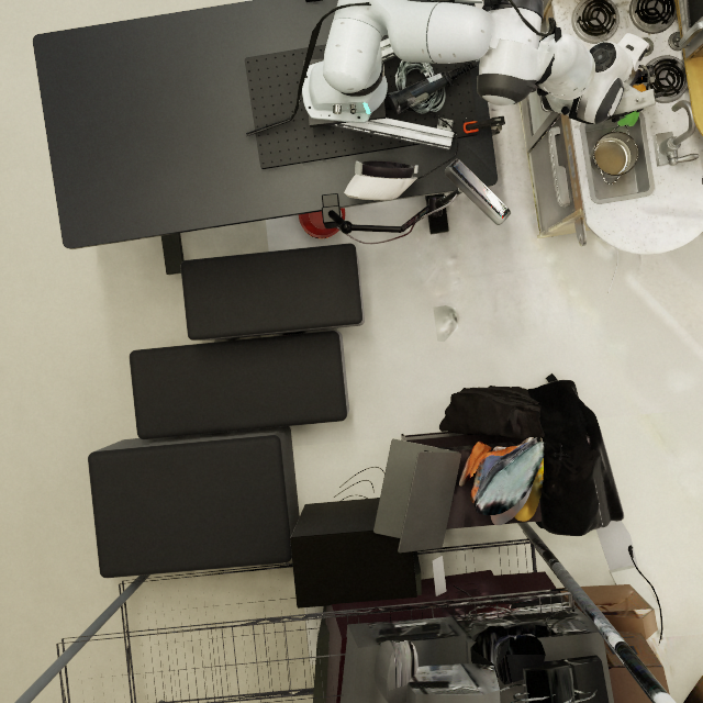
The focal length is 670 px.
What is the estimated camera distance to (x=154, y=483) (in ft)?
7.463

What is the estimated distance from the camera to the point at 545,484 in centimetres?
219.8

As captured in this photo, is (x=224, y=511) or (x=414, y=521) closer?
(x=414, y=521)

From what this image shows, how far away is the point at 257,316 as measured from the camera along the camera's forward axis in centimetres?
217.7

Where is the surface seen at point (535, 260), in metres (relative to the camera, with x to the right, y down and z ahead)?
(0.693, -0.341, 2.521)

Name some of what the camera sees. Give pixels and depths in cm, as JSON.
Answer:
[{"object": "silver pot", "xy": [609, 158], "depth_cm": 200.9}, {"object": "black bag", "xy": [513, 415], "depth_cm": 216.0}]

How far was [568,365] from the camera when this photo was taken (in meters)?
2.525

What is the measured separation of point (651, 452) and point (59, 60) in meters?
2.368

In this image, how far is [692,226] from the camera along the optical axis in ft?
6.370

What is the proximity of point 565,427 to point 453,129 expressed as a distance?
1.090 m

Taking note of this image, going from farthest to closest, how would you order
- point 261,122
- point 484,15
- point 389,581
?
1. point 389,581
2. point 261,122
3. point 484,15

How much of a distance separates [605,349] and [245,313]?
1.350 m

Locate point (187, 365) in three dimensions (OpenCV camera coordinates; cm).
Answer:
(-57.4, 4.8, 234.2)

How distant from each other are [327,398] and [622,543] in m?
1.257

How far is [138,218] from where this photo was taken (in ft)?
6.111

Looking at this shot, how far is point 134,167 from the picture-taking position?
1860mm

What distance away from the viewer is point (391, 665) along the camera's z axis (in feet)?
5.558

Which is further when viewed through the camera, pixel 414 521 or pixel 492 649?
pixel 414 521
